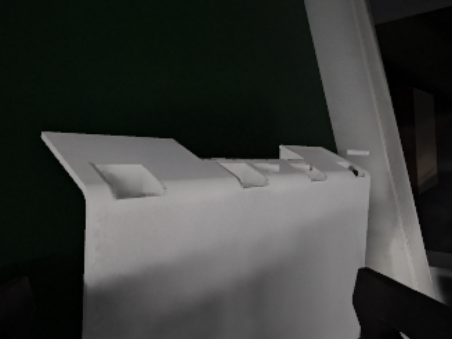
fingertip approach distance the white plastic housing @ [214, 285]: 3.0 centimetres
fingertip approach distance the spot at [289, 143]: 15.9 centimetres
the spot at [289, 143] side relative to gripper (left/right): right
